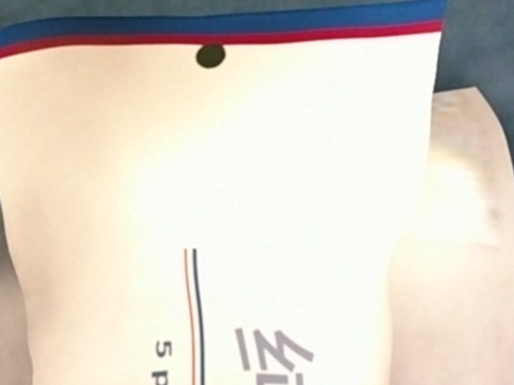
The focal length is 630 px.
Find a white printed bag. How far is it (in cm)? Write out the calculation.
Pixel: (190, 229)
Endpoints: (9, 250), (391, 250)
Size in pixels = 391 - 9 = 382 px
True size ~ 9.6 cm
Depth = focal length * true size / size in pixels = 630 * 9.6 / 382 = 15.8 cm
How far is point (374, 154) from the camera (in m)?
0.15
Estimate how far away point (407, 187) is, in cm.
15.3
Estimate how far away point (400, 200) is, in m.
0.15
